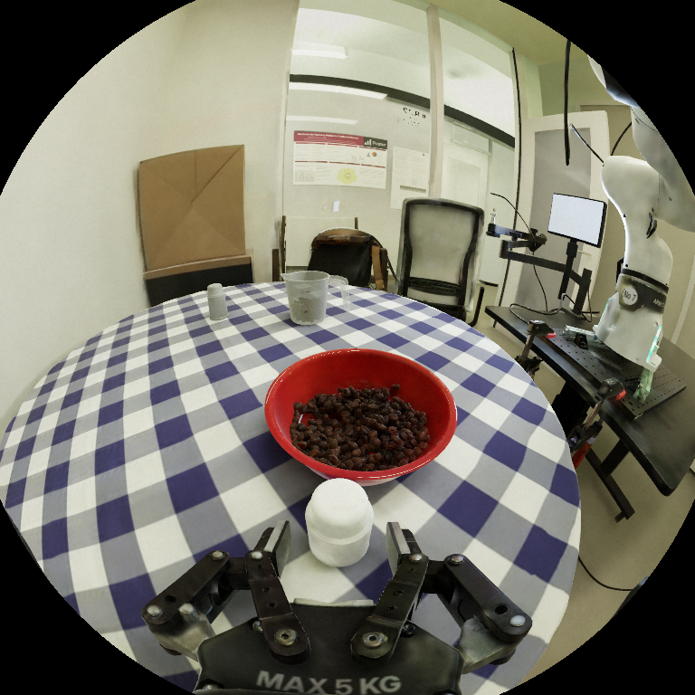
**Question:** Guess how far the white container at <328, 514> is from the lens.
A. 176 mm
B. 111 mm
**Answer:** B

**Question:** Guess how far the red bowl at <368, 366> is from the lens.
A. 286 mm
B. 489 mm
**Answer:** A

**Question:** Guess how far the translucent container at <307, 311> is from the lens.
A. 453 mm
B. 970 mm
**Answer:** A

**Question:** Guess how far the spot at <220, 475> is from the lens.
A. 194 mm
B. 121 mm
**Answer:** A

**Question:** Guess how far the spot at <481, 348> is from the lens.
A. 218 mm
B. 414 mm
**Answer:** B

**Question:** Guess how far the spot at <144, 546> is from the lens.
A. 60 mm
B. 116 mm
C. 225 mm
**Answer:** B

